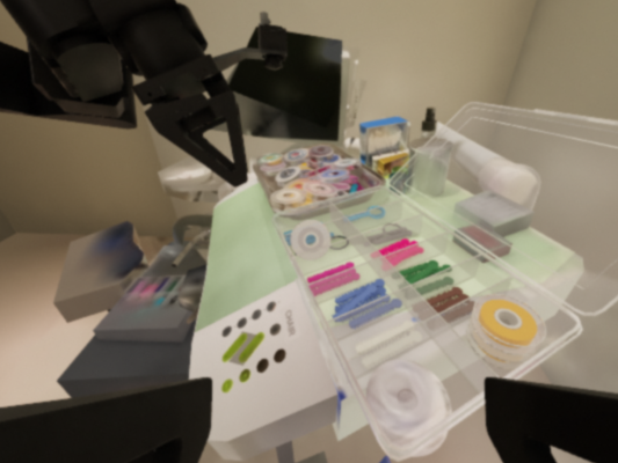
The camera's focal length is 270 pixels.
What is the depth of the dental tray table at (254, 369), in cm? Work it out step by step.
Physical span ≈ 13.8 cm
Edge pixels: (233, 312), (283, 444)
Apparent span = √((283 − 233)² + (444 − 312)²) = 141 px
Depth = focal length × physical span / apparent span = 270 × 13.8 / 141 = 26.4 cm
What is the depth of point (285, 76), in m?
0.78
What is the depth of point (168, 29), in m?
0.22
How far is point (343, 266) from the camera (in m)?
0.32
